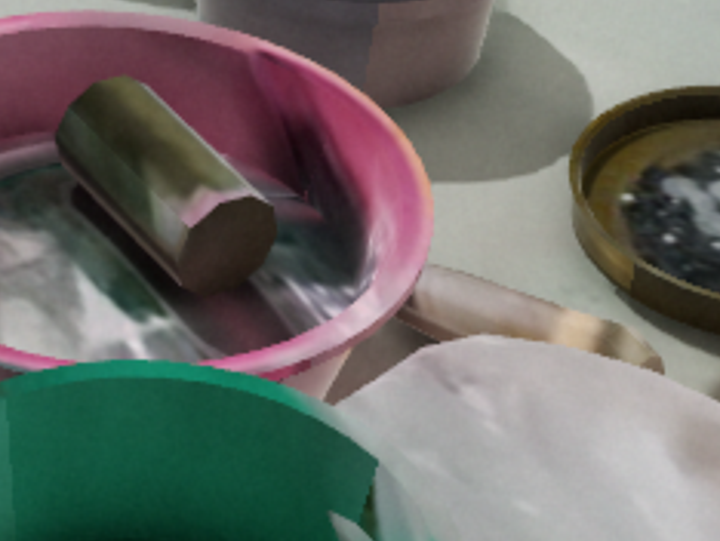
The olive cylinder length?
It measures roughly 6.5 cm.
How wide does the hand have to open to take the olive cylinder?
I'd say 2.9 cm.
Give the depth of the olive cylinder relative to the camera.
The olive cylinder sits about 76.0 cm away.
